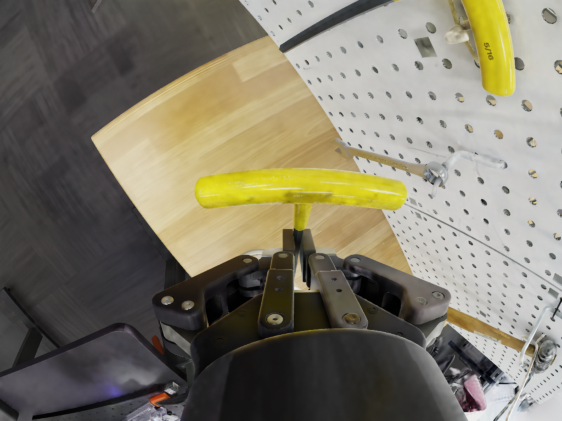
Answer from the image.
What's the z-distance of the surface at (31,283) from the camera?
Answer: Somewhere near 90.4 centimeters.
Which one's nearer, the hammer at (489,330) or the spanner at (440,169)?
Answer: The nearer one is the spanner.
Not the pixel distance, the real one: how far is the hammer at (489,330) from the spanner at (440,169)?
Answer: It's about 26.3 centimeters.
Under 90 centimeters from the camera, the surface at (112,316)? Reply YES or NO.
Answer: NO
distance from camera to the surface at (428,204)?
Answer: 28.3 centimeters, roughly.
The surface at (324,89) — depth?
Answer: Somewhere near 29.3 centimeters.
